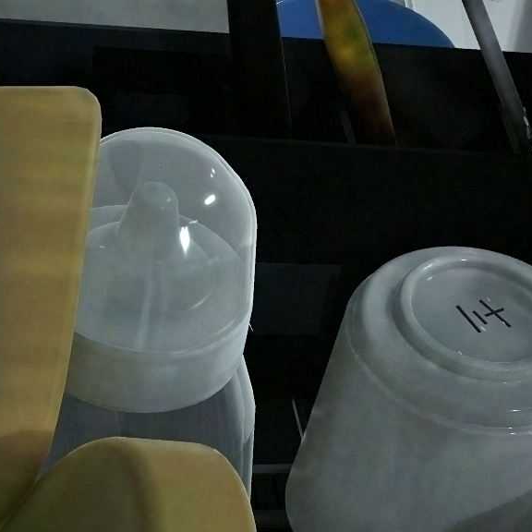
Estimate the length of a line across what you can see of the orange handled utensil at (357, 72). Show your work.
Actual size ≈ 1.4 cm
Edges: (337, 79), (378, 65)
Size in pixels = √((378 - 337)² + (79 - 65)²) = 43 px
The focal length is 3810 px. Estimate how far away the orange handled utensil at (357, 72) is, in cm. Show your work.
Distance from the camera = focal length × actual size / size in pixels = 3810 × 1.4 / 43 = 124.0 cm
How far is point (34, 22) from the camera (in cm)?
114.2
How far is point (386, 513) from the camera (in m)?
1.12
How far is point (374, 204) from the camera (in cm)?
114.6
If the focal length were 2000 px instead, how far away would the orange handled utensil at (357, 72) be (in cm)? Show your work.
Distance from the camera = focal length × actual size / size in pixels = 2000 × 1.4 / 43 = 65.1 cm
